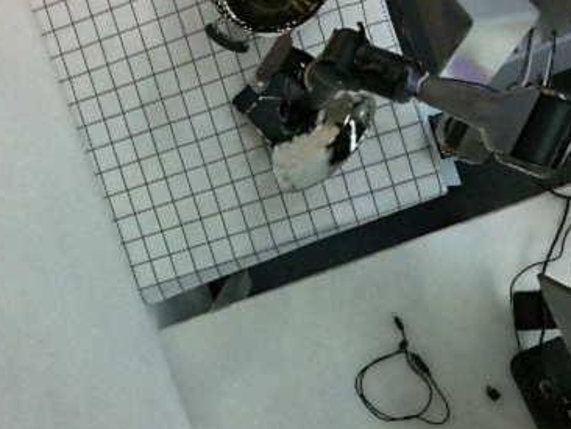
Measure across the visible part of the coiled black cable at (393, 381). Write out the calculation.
Actual size ≈ 13.4 cm
Endpoints: (363, 400), (425, 363)
Apparent size = √((425 - 363)² + (400 - 363)²) = 72 px
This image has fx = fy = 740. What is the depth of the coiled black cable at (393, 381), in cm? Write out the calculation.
Depth = focal length × actual size / apparent size = 740 × 13.4 / 72 = 137.7 cm
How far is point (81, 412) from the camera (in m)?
0.97
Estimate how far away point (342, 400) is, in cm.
139.6
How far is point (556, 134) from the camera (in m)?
0.86
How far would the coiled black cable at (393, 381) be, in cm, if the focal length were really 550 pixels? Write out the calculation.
Depth = focal length × actual size / apparent size = 550 × 13.4 / 72 = 102.4 cm
